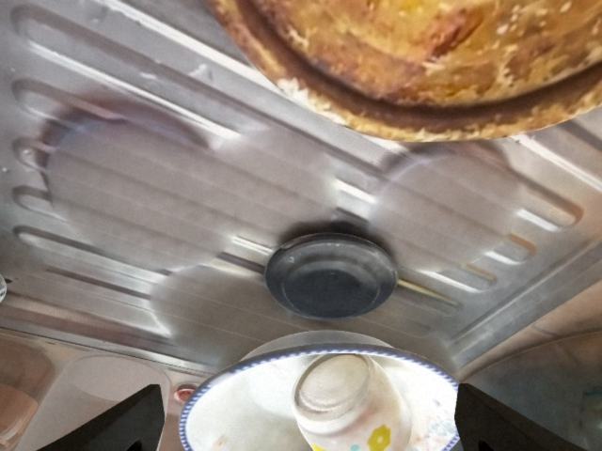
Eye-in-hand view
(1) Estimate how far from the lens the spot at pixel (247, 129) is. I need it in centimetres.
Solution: about 18.1 cm
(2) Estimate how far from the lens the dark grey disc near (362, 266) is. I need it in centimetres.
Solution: about 22.0 cm
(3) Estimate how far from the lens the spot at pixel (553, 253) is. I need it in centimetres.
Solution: about 23.5 cm
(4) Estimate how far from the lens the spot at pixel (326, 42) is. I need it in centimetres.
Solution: about 15.2 cm
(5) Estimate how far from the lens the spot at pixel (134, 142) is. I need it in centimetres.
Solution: about 18.6 cm
